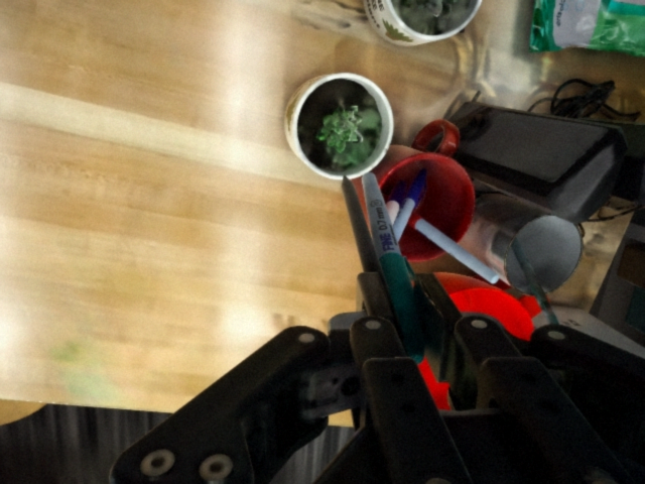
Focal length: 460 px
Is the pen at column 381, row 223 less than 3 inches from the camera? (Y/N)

N.

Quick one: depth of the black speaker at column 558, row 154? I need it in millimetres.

Approximately 291 millimetres.

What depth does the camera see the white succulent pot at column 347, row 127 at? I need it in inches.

I'd estimate 14.2 inches.

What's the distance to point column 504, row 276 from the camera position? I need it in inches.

Point column 504, row 276 sits about 15.1 inches away.

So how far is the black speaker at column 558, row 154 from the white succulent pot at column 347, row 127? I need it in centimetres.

roughly 15.2 centimetres

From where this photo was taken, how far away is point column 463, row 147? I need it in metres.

Point column 463, row 147 sits about 0.380 metres away.

